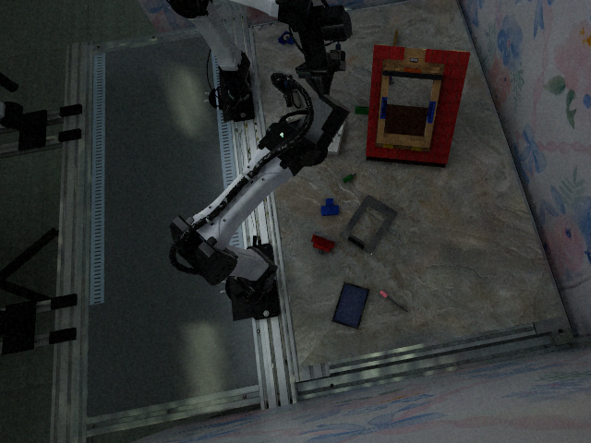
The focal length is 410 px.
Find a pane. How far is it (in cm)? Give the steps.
Pixel: (354, 293)
Edges: (344, 325), (357, 285)
Apparent size = √((357 - 344)² + (325 - 285)²) = 42 px
Physical size ≈ 10.9 cm
Depth = focal length · physical size / apparent size = 410 · 10.9 / 42 = 106.4 cm
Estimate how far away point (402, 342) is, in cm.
105.2
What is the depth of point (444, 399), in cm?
52.8
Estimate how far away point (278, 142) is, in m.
0.697
